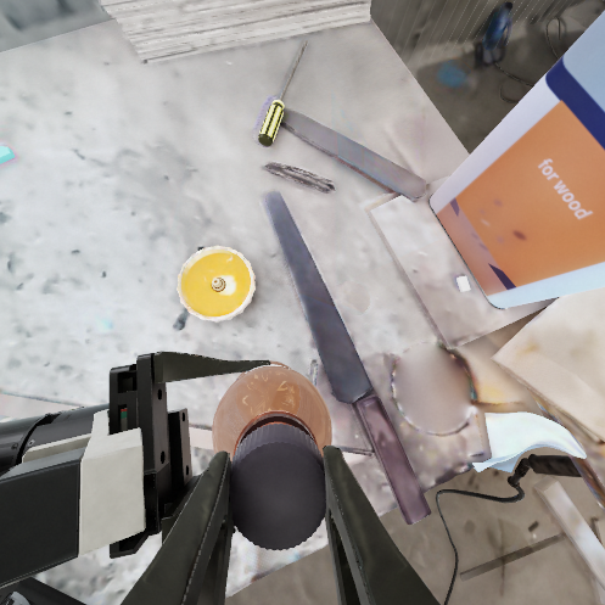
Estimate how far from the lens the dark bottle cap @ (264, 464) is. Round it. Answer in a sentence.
From the viewpoint of this photo, the dark bottle cap @ (264, 464) is 3 inches away.
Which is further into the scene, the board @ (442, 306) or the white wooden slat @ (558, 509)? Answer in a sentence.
When the board @ (442, 306) and the white wooden slat @ (558, 509) are compared by camera distance, the farther is the white wooden slat.
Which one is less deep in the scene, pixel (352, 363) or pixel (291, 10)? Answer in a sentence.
Comparing how far pixel (352, 363) and pixel (291, 10) are from the camera, the nearer is pixel (352, 363).
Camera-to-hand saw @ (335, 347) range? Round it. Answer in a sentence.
The camera is separated from the hand saw @ (335, 347) by 15 inches.
